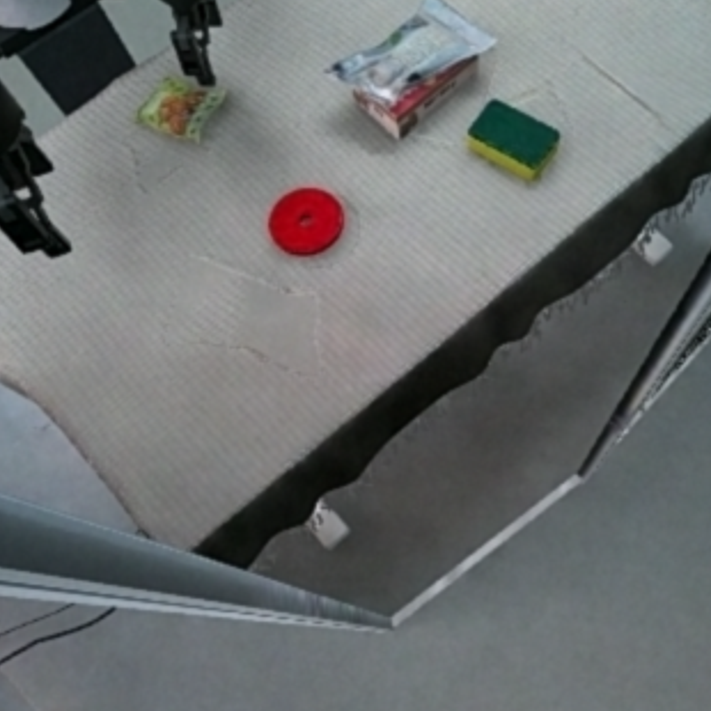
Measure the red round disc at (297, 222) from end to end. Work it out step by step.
Real span ≈ 9.8 cm
Endpoints: (268, 222), (344, 222)
Apparent span = 344 - 268 = 76 px
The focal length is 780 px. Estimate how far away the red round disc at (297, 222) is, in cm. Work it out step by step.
Distance = focal length * real span / apparent span = 780 * 9.8 / 76 = 100.6 cm
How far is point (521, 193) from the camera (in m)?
1.010
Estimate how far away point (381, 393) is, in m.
0.940
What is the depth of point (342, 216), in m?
1.004
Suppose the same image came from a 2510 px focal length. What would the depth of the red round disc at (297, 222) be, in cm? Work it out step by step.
Distance = focal length * real span / apparent span = 2510 * 9.8 / 76 = 323.7 cm
